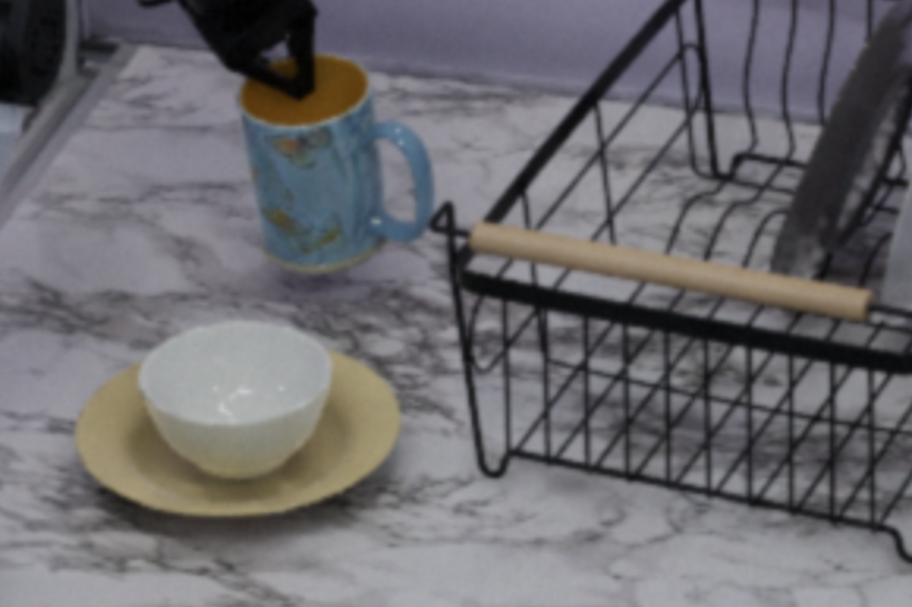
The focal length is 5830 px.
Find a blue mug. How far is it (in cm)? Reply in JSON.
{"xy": [316, 158], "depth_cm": 363.2}
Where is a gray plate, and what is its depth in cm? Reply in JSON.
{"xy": [882, 92], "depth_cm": 359.9}
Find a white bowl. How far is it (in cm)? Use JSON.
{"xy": [228, 413], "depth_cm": 357.7}
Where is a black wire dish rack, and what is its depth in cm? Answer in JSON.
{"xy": [677, 275], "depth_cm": 336.2}
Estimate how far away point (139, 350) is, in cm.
368.8
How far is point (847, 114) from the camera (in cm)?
356.7
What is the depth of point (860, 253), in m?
3.753
